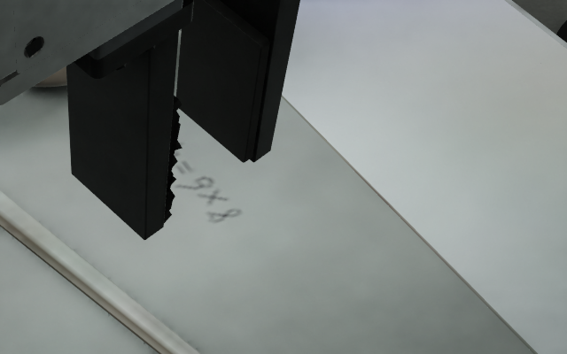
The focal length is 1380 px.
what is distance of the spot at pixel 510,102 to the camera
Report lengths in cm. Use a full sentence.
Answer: The spot at pixel 510,102 appears at a camera distance of 48.6 cm.
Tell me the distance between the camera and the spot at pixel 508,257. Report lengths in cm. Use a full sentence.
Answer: Looking through the camera, the spot at pixel 508,257 is about 42.1 cm away.
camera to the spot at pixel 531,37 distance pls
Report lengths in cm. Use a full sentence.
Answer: The estimated depth of the spot at pixel 531,37 from the camera is 51.9 cm.
